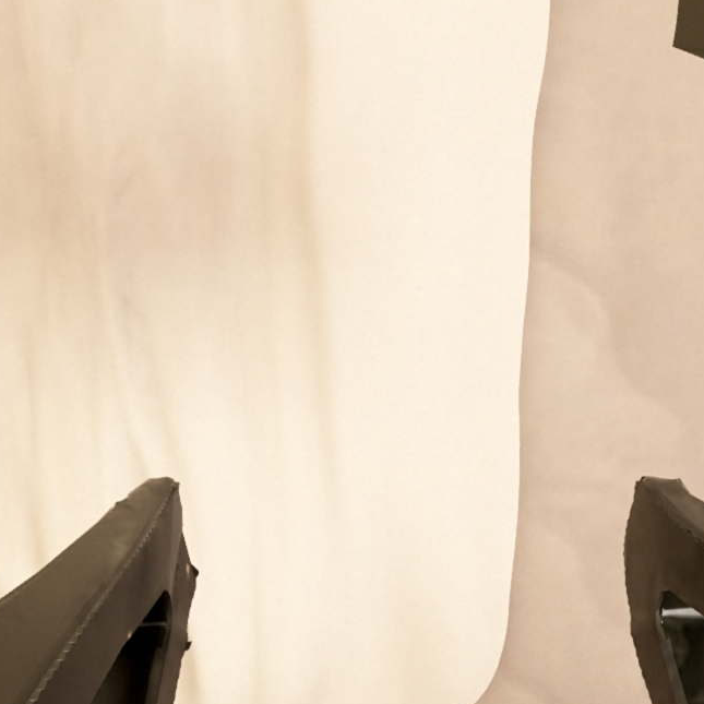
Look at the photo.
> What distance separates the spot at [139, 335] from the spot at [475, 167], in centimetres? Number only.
10.4
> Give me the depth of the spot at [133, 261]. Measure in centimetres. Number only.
22.8
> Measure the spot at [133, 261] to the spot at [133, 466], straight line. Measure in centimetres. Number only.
6.4
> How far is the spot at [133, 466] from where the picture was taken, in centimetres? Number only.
25.0
